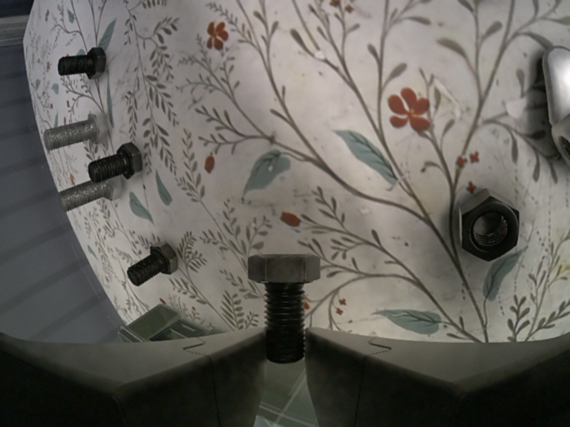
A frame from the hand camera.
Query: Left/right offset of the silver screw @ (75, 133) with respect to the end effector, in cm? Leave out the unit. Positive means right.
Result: -14.9
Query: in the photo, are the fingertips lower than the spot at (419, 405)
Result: no
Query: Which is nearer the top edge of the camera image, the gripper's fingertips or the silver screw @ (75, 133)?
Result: the silver screw @ (75, 133)
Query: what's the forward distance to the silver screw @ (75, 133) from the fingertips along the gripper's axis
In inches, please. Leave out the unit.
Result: 2.8
